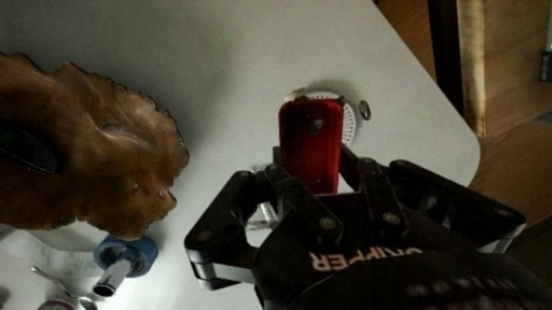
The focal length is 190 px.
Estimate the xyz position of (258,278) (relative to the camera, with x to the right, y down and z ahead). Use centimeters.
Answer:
(-0.6, 4.2, 6.4)

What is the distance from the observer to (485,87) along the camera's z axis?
0.244m

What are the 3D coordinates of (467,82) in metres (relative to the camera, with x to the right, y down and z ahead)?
(0.266, -0.101, 0.262)

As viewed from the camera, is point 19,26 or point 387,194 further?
point 19,26

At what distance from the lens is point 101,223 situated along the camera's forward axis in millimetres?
268

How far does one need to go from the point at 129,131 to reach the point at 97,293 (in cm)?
26.5

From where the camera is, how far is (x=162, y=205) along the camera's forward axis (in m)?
0.254

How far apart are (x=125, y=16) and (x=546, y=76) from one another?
1.654 ft

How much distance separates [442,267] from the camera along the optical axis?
35 mm

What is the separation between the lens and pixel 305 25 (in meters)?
0.215

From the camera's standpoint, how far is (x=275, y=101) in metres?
0.251

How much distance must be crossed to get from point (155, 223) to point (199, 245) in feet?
1.085

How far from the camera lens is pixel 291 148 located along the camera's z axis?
0.168 m

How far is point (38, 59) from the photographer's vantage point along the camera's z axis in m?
0.221

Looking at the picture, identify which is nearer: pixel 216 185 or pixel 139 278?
pixel 216 185

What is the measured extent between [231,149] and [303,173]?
138 mm
